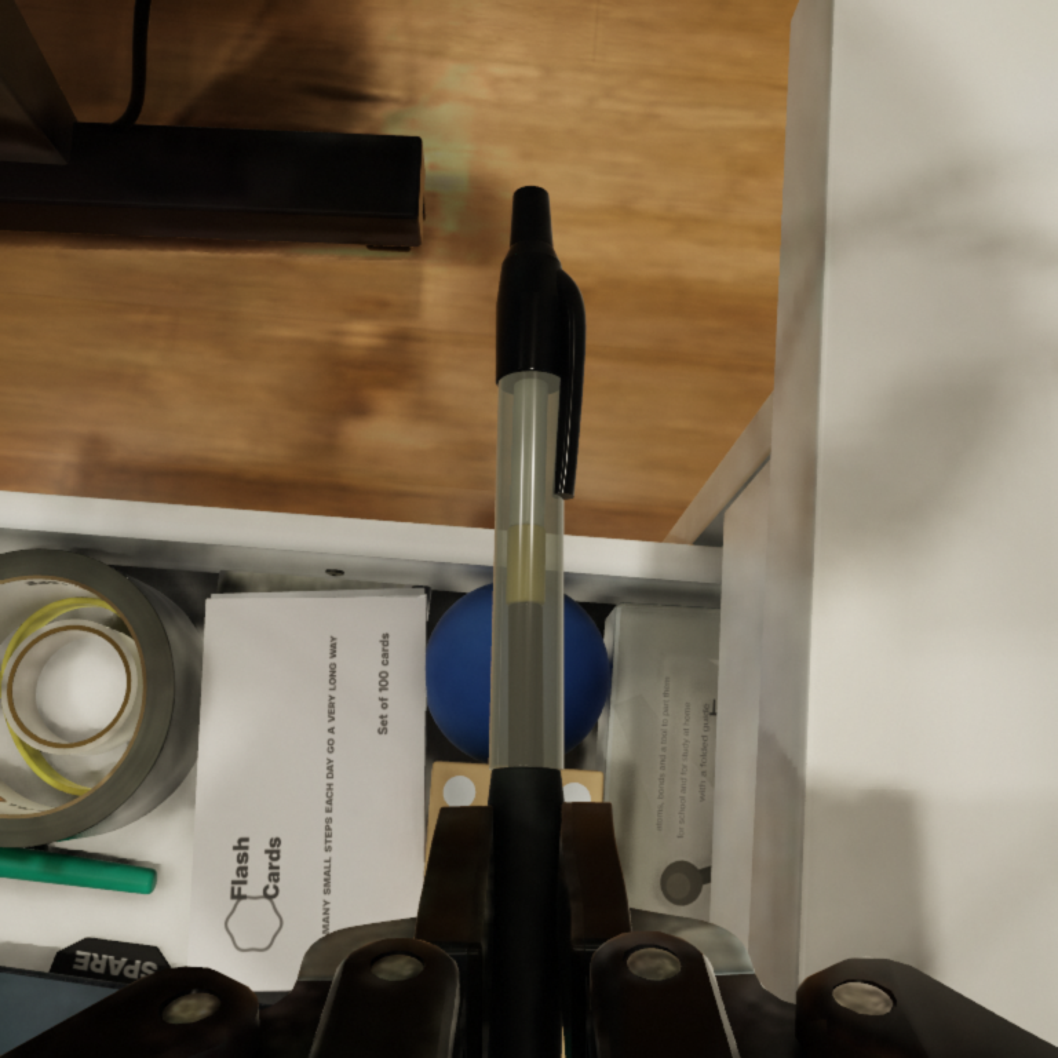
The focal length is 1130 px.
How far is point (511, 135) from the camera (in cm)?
102.9
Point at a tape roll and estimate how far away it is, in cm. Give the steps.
Pixel: (64, 631)
Opposite edges: (72, 619), (72, 754)
Span in pixels = 754 − 619 = 135 px
Physical span ≈ 4.7 cm
Distance from the camera = focal length × physical span ÷ span in pixels = 1130 × 4.7 ÷ 135 = 39.3 cm
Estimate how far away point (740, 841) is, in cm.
28.8
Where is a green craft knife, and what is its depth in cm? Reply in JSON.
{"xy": [69, 868], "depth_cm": 39.9}
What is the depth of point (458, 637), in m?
0.375
